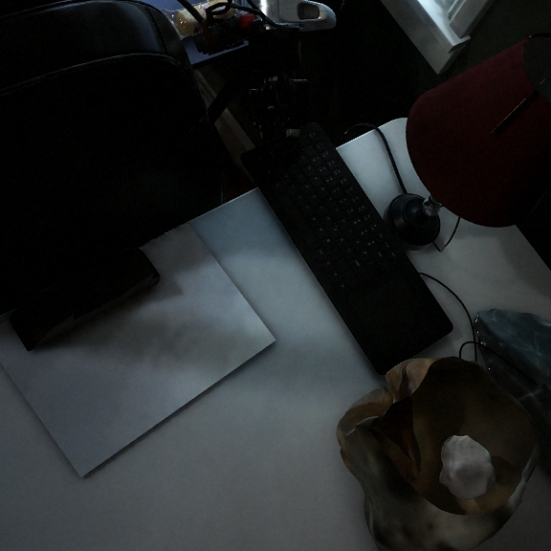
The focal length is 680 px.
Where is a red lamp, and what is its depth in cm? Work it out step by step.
Position in the image: (495, 166)
Opposite edges: (453, 77), (528, 216)
Size in the image = sqrt((528 - 453)^2 + (216 - 77)^2) = 158 px
True size: about 19.2 cm
Distance = focal length * true size / size in the image = 680 * 19.2 / 158 = 82.6 cm
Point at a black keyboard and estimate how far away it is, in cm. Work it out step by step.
Position in the image: (340, 218)
Opposite edges: (276, 137), (418, 353)
Size in the image = sqrt((418 - 276)^2 + (353 - 137)^2) = 258 px
True size: about 37.2 cm
Distance = focal length * true size / size in the image = 680 * 37.2 / 258 = 98.0 cm
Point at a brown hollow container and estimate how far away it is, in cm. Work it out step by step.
Position in the image: (465, 459)
Opposite edges: (408, 359), (478, 546)
Size in the image = sqrt((478 - 408)^2 + (546 - 359)^2) = 200 px
True size: about 22.3 cm
Distance = focal length * true size / size in the image = 680 * 22.3 / 200 = 75.8 cm
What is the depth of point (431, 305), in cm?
96.5
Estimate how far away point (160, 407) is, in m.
0.801
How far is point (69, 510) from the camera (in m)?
0.734
